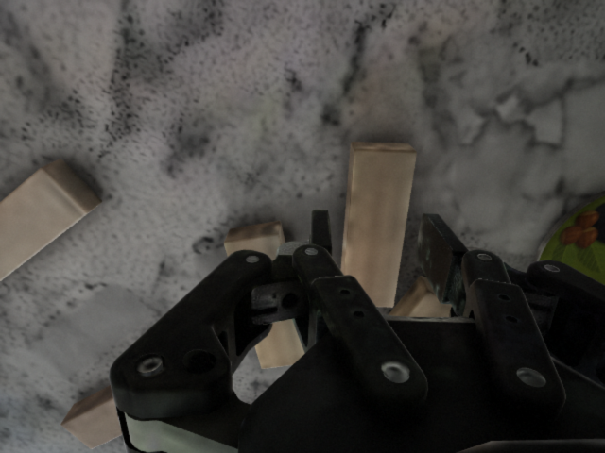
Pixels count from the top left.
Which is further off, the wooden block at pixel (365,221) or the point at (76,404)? The point at (76,404).
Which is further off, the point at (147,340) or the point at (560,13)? The point at (560,13).
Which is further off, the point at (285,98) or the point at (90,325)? The point at (90,325).
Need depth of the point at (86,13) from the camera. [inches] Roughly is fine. Around 6 inches.
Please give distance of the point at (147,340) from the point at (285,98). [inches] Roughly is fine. Around 4 inches.
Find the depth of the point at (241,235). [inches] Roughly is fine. Around 7 inches.
